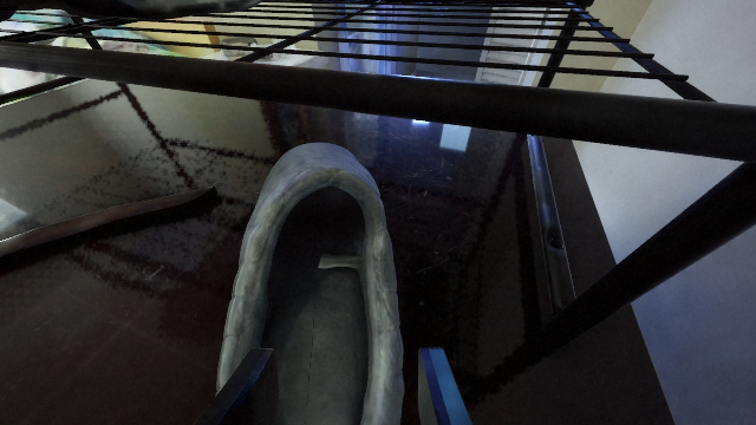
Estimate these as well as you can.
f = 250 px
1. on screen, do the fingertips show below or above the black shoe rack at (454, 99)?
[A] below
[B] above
A
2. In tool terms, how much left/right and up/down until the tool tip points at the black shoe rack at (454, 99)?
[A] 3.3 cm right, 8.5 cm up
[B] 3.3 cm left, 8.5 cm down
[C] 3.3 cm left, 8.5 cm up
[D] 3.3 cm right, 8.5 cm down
A
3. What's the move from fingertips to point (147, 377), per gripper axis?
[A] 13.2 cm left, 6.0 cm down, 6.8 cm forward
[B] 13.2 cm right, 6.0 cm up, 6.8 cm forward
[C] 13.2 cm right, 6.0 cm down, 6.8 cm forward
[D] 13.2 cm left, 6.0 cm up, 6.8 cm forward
A
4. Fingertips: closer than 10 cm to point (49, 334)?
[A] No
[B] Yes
A
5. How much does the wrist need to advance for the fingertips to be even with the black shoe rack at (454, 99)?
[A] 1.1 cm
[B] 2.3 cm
A
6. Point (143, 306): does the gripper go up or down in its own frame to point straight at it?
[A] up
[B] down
B
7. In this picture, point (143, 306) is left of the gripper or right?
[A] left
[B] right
A
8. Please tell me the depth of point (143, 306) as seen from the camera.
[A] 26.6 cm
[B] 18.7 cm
B
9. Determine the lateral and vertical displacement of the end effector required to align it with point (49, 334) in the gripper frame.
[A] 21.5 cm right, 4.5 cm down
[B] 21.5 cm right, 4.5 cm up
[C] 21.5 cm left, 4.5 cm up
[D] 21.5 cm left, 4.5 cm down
D
